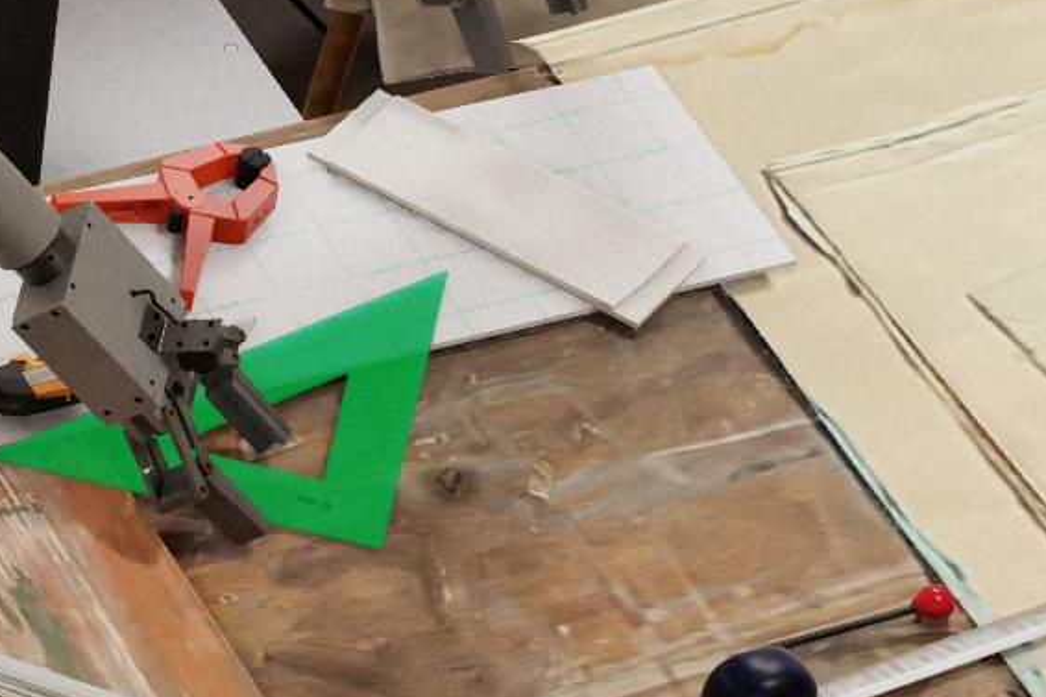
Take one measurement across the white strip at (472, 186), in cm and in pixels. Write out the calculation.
True size ≈ 21.5 cm
Opposite edges: (360, 130), (653, 277)
Size in pixels = √((653 - 360)² + (277 - 130)²) = 328 px
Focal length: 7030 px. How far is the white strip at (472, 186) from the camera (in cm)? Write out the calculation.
Distance = focal length × true size / size in pixels = 7030 × 21.5 / 328 = 460.8 cm
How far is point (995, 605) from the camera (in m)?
4.243
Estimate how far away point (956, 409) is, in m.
4.364
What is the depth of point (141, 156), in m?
4.850
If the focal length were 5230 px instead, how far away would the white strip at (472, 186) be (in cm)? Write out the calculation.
Distance = focal length × true size / size in pixels = 5230 × 21.5 / 328 = 342.8 cm
